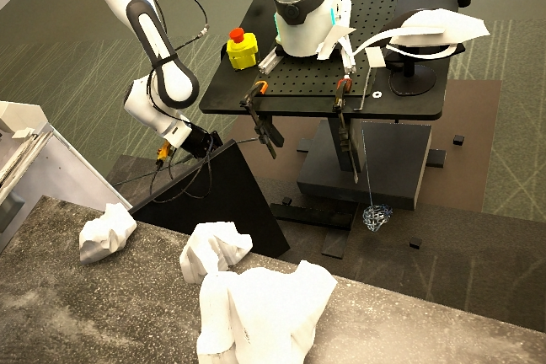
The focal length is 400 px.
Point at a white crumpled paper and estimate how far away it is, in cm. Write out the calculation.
Position in the image: (117, 228)
Edge pixels: (80, 257), (128, 213)
Size in pixels = sqrt((128 - 80)**2 + (257 - 213)**2) = 65 px
True size ~ 12.0 cm
Depth = focal length * true size / size in pixels = 400 * 12.0 / 65 = 73.8 cm
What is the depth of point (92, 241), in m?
0.69
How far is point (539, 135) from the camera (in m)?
1.48
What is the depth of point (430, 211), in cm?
145.9
